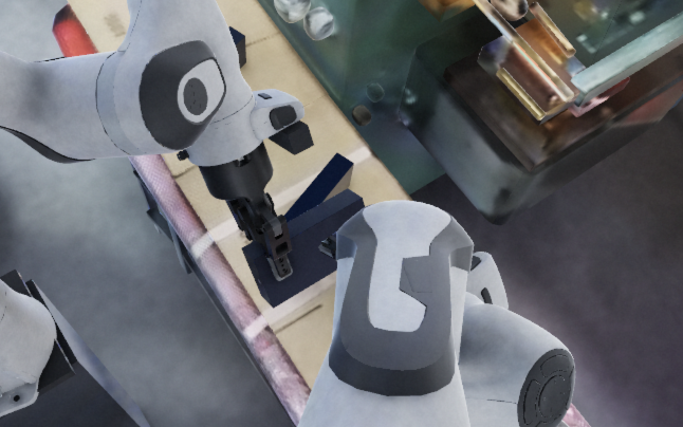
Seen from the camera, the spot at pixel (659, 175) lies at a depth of 2.13 metres.
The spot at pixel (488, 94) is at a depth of 1.28 metres.
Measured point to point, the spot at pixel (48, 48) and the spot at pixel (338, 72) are 1.28 metres apart.
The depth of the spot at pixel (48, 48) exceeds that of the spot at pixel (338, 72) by 0.89 metres.
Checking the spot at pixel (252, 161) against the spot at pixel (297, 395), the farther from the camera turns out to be the spot at pixel (297, 395).
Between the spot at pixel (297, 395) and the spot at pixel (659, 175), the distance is 1.53 metres.
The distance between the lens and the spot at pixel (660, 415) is 1.79 metres.
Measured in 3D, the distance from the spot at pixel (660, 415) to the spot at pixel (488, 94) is 1.05 metres.
